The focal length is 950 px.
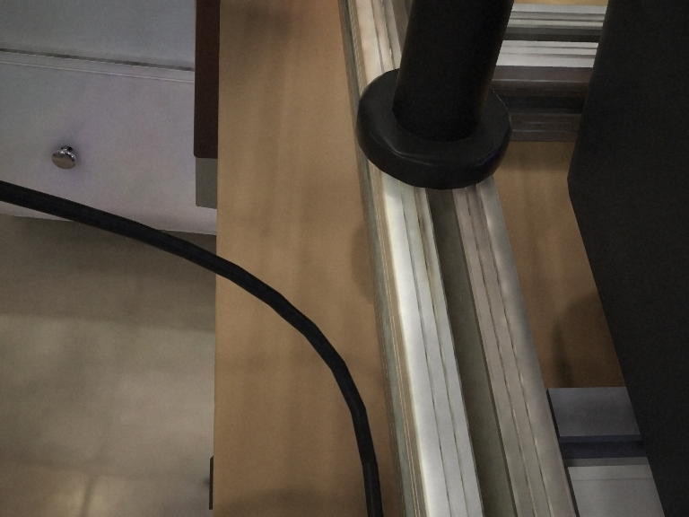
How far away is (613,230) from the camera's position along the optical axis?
0.805 ft

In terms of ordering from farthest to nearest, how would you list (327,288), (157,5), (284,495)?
(157,5)
(327,288)
(284,495)

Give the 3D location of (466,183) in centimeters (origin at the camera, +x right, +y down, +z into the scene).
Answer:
(3.8, -2.3, 29.3)

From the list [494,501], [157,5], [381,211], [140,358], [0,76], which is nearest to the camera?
[494,501]

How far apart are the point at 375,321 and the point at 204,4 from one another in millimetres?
237

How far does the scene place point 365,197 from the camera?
1.073 feet

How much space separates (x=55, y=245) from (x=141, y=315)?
0.187 metres

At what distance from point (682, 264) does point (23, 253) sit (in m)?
1.327

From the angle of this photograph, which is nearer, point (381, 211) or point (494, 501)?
point (494, 501)

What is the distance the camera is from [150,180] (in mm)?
1240

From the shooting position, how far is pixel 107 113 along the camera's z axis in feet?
3.781

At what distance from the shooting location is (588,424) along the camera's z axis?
24.8cm

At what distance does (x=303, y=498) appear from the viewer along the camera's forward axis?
265mm

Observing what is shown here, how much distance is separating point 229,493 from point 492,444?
0.074m

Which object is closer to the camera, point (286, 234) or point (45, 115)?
point (286, 234)

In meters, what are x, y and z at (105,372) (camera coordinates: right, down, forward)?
(-0.327, 0.156, 1.296)

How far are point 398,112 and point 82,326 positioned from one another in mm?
1125

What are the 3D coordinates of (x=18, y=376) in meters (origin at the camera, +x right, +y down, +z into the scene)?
(-0.440, 0.159, 1.279)

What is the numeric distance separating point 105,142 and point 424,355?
1003 mm

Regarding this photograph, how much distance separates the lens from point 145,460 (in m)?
1.220

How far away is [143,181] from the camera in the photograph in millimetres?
1242

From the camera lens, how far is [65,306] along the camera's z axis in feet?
4.455

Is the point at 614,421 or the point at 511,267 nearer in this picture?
the point at 614,421
